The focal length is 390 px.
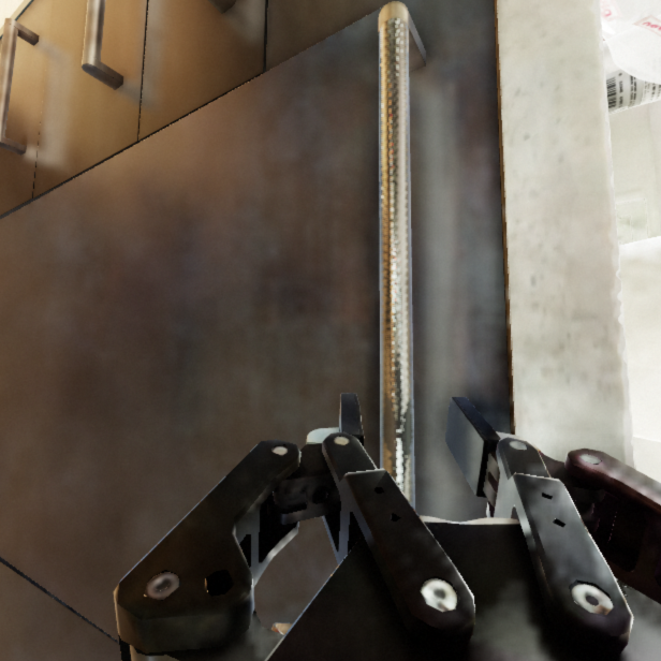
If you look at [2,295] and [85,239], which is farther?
[2,295]

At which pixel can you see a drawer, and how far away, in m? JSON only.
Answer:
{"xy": [78, 81], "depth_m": 0.444}

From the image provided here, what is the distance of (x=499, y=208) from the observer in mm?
176

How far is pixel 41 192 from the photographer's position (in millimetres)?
469

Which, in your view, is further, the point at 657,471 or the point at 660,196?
the point at 660,196

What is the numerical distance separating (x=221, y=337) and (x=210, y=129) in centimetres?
16.4

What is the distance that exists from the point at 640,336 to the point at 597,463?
1.145 feet

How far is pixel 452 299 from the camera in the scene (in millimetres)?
183

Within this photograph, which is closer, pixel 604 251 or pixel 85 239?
pixel 604 251

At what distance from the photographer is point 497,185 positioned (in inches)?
6.99

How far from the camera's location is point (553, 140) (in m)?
0.155

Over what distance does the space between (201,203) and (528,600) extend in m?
0.301

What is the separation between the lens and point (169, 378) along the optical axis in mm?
294

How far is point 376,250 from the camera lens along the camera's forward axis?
0.684 feet

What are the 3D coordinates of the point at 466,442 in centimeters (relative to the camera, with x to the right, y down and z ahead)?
(5.0, 4.1, 14.2)

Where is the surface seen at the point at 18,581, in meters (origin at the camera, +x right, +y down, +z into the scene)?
(-0.314, 0.253, 0.390)

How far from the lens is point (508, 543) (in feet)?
0.279

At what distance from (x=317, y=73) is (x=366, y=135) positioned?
0.213 ft
